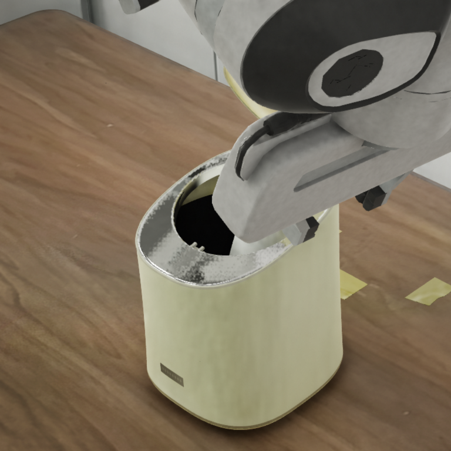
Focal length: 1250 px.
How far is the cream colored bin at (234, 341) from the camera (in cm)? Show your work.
True span ~ 14.4 cm
Edges: (141, 291), (339, 285)
Span in pixels = sqrt((339 - 141)**2 + (291 - 285)**2) = 198 px
Depth = focal length * true span / span in pixels = 1250 * 14.4 / 198 = 90.9 cm
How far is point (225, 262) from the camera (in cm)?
85.0
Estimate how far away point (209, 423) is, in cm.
90.8
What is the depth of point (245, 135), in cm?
69.3
